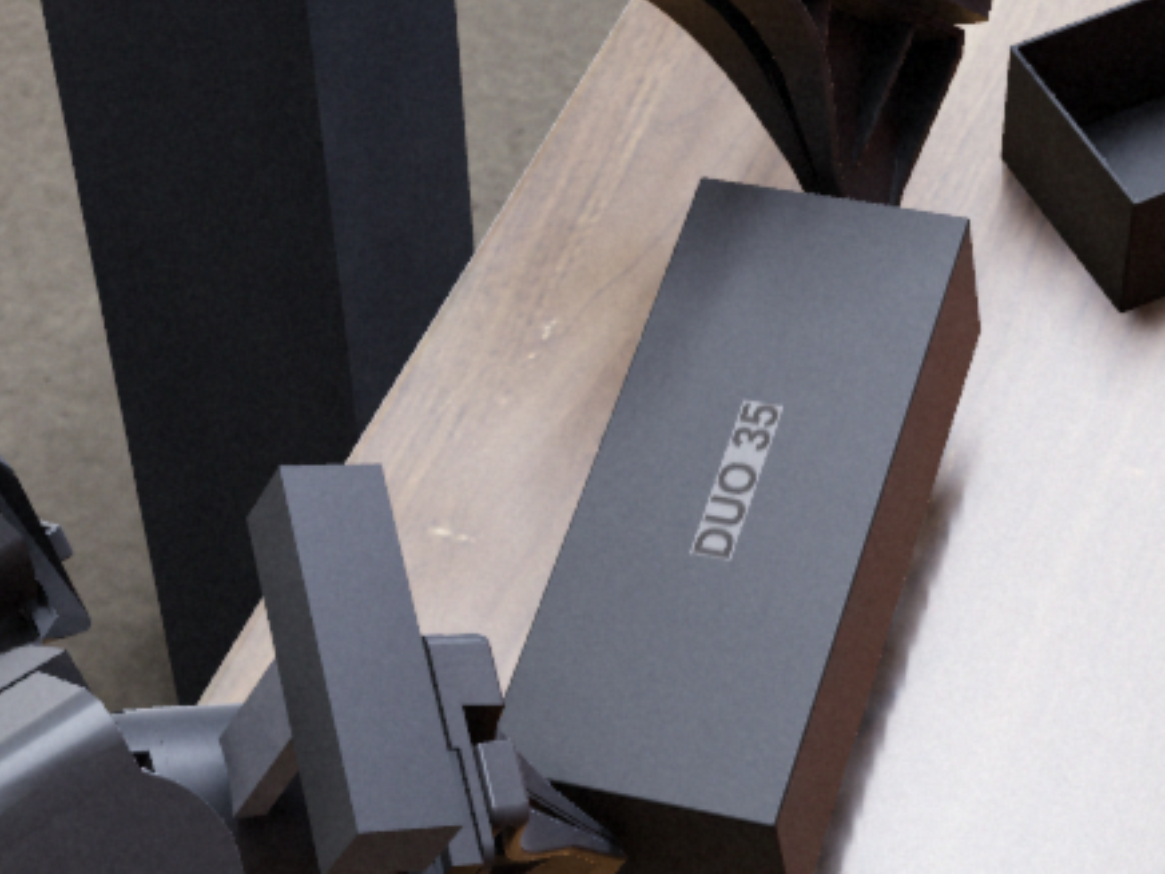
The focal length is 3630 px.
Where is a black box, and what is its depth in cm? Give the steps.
Location: (709, 570)
Opposite edges: (585, 481), (903, 580)
Size in pixels = √((903 − 585)² + (580 − 481)²) = 333 px
True size ≈ 9.6 cm
Depth = focal length × true size ÷ size in pixels = 3630 × 9.6 ÷ 333 = 104.6 cm
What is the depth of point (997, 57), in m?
1.231
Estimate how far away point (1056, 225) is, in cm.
117.5
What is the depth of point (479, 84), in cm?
243.2
